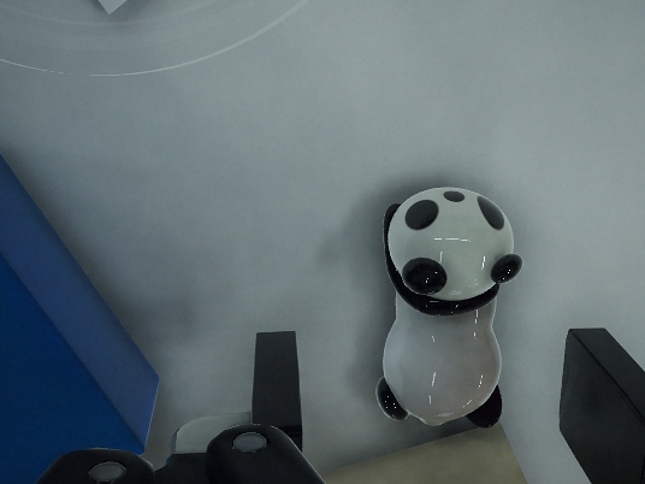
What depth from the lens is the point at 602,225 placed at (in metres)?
0.191

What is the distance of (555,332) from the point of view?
19.8cm

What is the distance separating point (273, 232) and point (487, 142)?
1.85 inches

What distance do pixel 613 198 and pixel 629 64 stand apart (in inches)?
1.08

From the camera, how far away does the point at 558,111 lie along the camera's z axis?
182 millimetres

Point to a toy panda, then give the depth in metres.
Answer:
(436,246), 0.169 metres

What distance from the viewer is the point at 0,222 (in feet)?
0.530

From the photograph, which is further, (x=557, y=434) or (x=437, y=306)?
(x=557, y=434)

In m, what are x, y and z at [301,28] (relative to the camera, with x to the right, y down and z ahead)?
(-0.004, -0.041, 0.174)

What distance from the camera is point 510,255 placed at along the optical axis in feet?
0.549

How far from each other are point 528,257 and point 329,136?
0.050 m

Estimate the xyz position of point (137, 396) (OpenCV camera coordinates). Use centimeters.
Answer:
(-3.6, 3.0, 17.9)

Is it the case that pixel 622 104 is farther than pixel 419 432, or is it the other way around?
pixel 419 432

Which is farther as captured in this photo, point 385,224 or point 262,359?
point 385,224

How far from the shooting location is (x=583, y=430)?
16.0cm

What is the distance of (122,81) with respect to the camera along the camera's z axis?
0.175 meters

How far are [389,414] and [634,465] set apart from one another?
63 millimetres

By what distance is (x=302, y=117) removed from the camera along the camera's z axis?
180 mm
